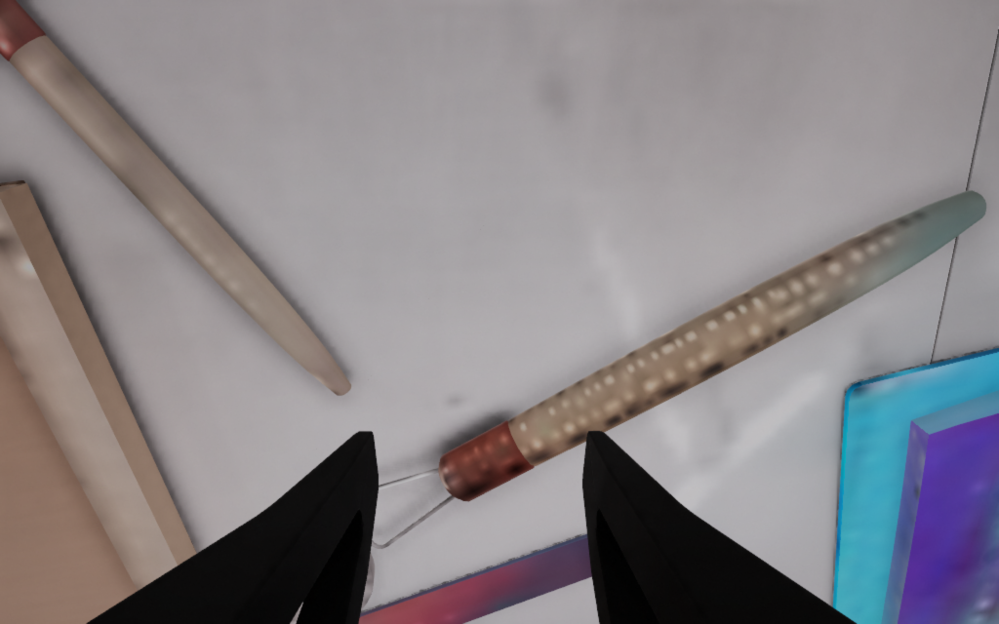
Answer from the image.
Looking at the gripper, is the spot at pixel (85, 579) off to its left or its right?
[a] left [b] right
[a] left
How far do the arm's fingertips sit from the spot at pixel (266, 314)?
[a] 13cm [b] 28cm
[a] 13cm
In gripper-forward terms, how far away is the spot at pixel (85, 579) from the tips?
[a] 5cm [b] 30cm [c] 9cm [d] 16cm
[c] 9cm
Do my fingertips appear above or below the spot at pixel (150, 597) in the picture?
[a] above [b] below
[a] above
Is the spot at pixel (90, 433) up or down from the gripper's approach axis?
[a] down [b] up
[a] down
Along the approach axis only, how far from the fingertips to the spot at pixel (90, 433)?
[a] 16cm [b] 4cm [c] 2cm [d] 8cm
[d] 8cm
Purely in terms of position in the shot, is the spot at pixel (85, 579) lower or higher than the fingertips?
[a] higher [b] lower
[b] lower
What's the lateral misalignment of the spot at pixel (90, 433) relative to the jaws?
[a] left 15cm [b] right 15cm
[a] left 15cm
